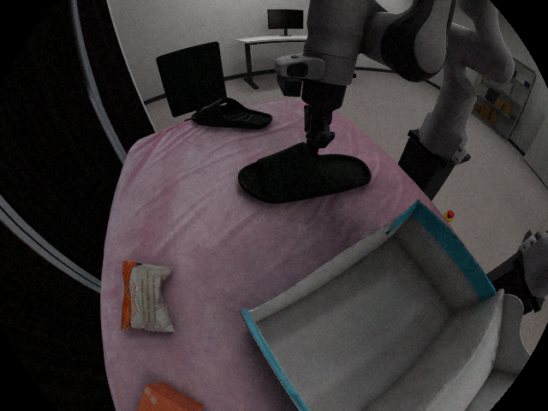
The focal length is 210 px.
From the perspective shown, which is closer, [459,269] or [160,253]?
[459,269]

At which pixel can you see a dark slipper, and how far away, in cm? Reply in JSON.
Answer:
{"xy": [288, 169], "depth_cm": 35.8}

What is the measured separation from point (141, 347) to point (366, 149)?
624 mm

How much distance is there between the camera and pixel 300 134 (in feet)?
1.720

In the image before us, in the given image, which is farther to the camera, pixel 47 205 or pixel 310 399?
pixel 47 205

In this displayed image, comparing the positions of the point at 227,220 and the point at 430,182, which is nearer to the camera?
the point at 227,220

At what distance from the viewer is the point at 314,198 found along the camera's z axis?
0.381 m

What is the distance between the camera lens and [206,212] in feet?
1.204

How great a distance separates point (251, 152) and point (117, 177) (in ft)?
1.973

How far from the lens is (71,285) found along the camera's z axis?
0.359 metres

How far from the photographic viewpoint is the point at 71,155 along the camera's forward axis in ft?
1.308

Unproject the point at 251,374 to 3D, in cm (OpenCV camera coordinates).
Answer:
(-2.9, 21.7, 19.9)

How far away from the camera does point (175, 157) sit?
48.3 centimetres

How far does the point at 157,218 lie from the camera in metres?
0.361

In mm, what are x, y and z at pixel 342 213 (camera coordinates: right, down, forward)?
(123, 15, 356)

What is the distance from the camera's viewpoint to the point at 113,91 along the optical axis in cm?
87.3

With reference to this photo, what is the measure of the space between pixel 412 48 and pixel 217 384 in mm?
481

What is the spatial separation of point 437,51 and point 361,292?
1.129 feet
